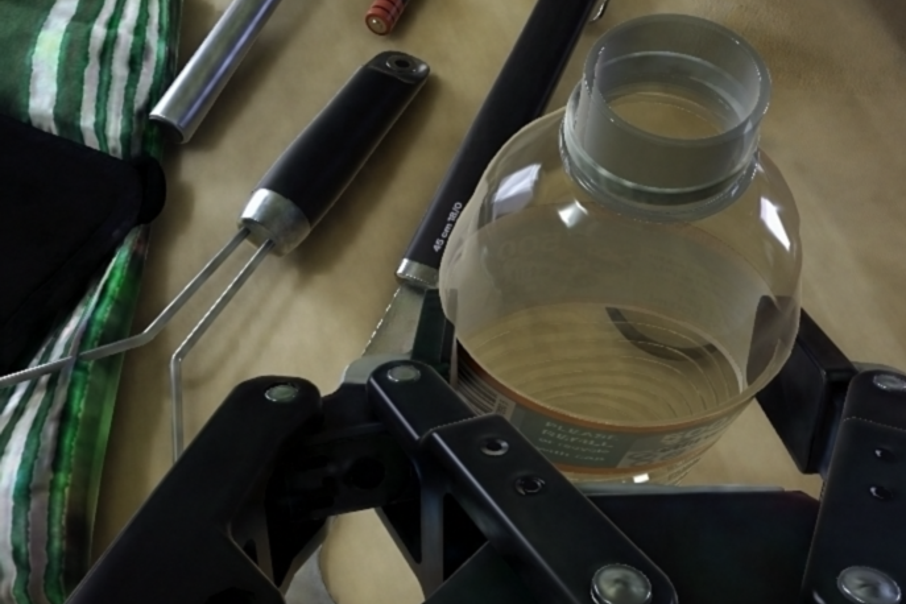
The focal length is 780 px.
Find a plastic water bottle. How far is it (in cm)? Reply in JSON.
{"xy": [641, 271], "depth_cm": 11.7}
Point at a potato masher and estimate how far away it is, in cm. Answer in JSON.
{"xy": [380, 103], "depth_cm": 35.5}
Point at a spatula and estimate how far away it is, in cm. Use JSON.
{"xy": [190, 98], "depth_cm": 35.7}
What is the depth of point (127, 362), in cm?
31.5
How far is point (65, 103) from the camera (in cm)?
35.0
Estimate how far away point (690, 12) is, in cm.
42.2
